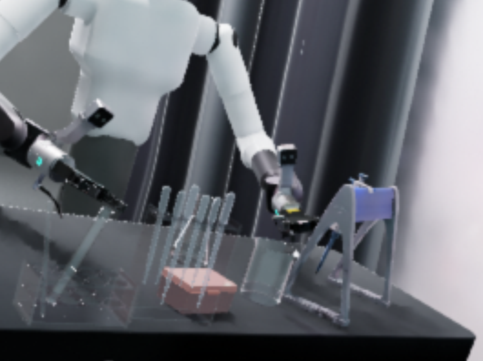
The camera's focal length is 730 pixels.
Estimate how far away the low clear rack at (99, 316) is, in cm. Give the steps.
Physical span ≈ 17.2 cm
Edge pixels: (16, 291), (134, 301)
Apparent span = √((134 − 16)² + (301 − 291)²) = 118 px
Depth = focal length × physical span ÷ apparent span = 730 × 17.2 ÷ 118 = 106.4 cm
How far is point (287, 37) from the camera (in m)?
2.856
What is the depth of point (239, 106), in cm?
200.0
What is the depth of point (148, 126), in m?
1.887
